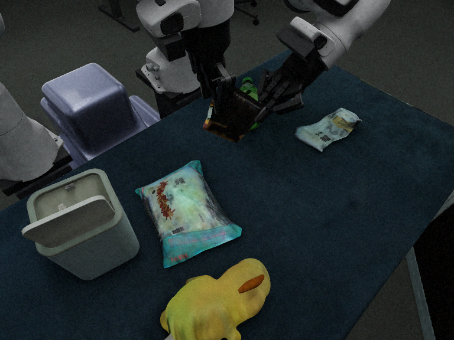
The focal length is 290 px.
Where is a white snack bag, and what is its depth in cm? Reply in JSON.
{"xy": [320, 134], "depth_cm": 82.9}
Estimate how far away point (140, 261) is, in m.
0.624
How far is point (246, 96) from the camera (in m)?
0.579
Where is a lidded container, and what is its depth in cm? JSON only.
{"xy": [80, 231], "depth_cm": 49.7}
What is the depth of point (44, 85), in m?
0.937
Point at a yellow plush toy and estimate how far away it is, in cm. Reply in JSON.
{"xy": [234, 297], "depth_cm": 49.7}
